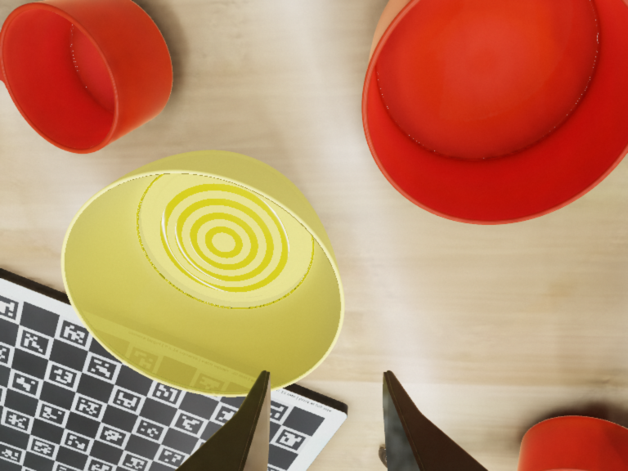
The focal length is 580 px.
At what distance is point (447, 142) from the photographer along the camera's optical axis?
0.238 m

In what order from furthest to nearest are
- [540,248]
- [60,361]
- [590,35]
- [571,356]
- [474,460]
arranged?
[60,361] > [571,356] > [540,248] > [590,35] > [474,460]

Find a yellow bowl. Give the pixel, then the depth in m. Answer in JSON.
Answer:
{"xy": [208, 307], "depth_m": 0.299}

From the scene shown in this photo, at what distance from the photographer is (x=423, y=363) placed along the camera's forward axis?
31.3 centimetres

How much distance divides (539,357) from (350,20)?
7.71 inches

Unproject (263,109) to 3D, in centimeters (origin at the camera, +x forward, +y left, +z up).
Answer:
(24.2, 2.1, 5.3)

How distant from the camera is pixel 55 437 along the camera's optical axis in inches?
14.96

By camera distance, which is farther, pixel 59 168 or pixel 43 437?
pixel 43 437

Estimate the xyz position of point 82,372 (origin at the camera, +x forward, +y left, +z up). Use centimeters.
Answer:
(34.0, 13.5, -8.0)

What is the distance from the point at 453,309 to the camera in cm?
29.0

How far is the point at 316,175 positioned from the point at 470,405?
0.166m

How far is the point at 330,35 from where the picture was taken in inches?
8.75

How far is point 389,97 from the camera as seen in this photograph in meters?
0.231

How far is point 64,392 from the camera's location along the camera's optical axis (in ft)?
1.156

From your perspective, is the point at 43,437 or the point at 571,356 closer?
the point at 571,356

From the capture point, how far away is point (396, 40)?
218mm

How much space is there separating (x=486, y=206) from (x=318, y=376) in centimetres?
15.9

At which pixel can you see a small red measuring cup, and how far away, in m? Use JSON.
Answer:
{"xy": [87, 51], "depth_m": 0.232}

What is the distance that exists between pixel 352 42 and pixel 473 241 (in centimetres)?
10.6
